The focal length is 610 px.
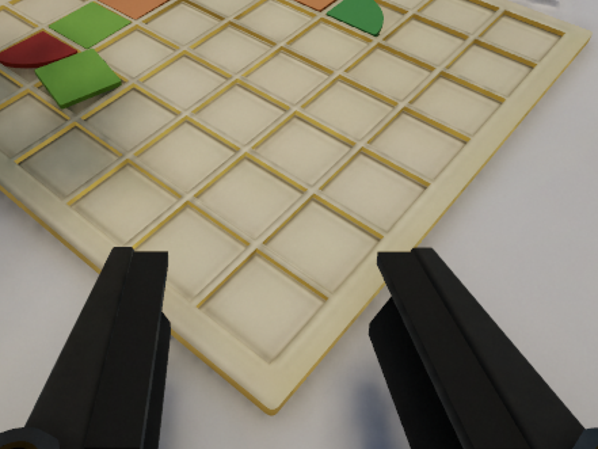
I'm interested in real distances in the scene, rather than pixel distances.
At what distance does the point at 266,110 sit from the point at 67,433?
16.8cm

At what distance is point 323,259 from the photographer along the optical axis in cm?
19.3

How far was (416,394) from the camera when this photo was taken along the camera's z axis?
0.120 m

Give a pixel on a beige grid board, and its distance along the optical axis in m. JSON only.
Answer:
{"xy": [286, 102], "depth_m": 0.234}

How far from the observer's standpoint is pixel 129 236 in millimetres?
191

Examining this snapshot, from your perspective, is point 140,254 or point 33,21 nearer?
point 140,254

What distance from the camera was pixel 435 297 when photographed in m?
0.122

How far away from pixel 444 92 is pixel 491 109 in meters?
0.019

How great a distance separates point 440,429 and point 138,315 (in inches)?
2.17

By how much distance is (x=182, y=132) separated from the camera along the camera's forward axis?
0.729ft

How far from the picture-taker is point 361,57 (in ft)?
0.842

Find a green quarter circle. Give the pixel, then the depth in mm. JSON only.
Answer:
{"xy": [365, 15], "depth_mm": 274}

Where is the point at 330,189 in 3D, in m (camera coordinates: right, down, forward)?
(0.010, -0.012, 0.212)

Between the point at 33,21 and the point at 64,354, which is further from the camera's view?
the point at 33,21

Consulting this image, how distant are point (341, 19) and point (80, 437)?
228 mm

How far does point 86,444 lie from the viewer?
83 mm

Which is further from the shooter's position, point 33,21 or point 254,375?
point 33,21

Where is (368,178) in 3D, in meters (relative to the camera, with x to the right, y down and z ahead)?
(0.023, -0.016, 0.216)

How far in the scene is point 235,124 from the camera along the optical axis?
0.227m
